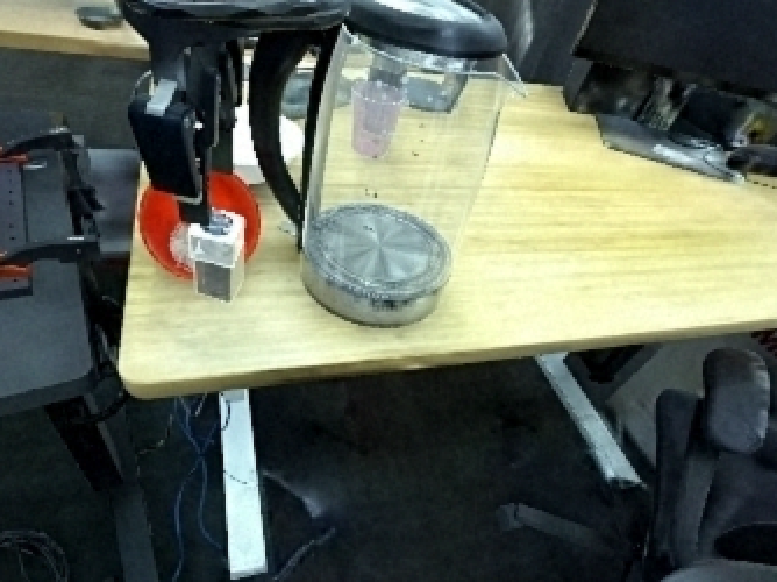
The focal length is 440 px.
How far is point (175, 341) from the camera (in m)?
0.38
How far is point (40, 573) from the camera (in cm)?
91.0
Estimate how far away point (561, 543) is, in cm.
113.7
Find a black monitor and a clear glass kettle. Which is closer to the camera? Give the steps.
Black monitor: pixel (692, 3), depth ≈ 70.2 cm
Clear glass kettle: pixel (401, 206), depth ≈ 33.3 cm
Comparison: 33.3 < 70.2
Closer to the camera: clear glass kettle
